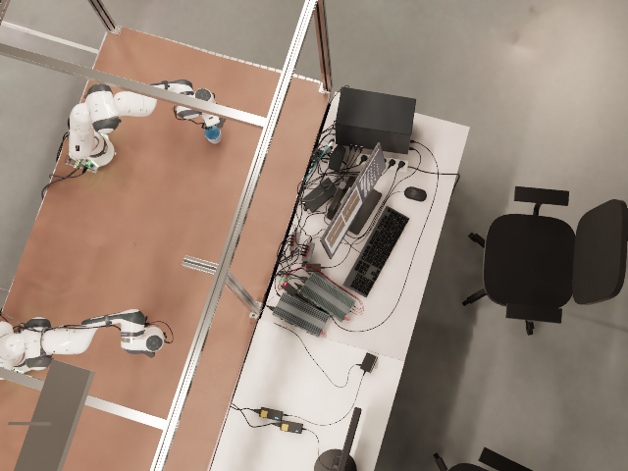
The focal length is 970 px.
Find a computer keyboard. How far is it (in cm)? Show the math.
Position in the image: (381, 235)
Opposite edges: (354, 291), (398, 211)
Span in the image = √((398 - 354)² + (291 - 211)²) = 91 px
True span ≈ 44.0 cm
Depth = focal length · true span / span in the image = 970 · 44.0 / 91 = 469.0 cm
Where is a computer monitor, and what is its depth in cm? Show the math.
Position in the image: (349, 200)
Opposite edges: (324, 249), (382, 154)
Span in the image = √((382 - 324)² + (249 - 154)²) = 111 px
True span ≈ 53.0 cm
Depth = focal length · true span / span in the image = 970 · 53.0 / 111 = 463.2 cm
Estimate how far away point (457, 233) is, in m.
5.433
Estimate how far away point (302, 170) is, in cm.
477.2
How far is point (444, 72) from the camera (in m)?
5.620
